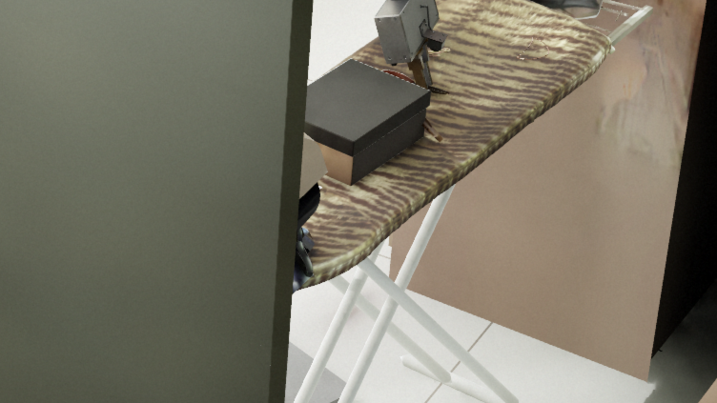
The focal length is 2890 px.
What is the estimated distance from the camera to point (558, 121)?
17.320 feet

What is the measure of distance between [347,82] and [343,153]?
168 millimetres

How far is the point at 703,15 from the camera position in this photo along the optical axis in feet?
16.462

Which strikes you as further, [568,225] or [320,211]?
[568,225]

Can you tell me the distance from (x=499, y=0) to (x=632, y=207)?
0.587m

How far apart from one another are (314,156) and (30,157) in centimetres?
54.5

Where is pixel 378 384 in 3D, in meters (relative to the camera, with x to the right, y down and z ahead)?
(0.036, 0.341, 5.379)

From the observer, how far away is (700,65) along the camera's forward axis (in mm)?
5177

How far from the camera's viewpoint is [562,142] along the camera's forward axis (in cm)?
529.6

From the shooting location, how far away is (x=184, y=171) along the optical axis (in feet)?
11.768

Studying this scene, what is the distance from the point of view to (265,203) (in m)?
3.557

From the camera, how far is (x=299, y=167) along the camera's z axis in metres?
3.507

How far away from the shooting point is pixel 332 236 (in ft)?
14.014

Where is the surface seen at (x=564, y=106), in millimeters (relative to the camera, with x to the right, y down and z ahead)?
(376, -174, 5256)

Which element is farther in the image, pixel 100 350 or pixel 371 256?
pixel 371 256

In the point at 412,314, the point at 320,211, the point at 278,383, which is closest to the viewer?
the point at 278,383

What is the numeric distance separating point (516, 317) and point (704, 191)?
17.03 inches

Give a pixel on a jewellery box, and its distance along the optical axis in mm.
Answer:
(352, 124), 4386 mm
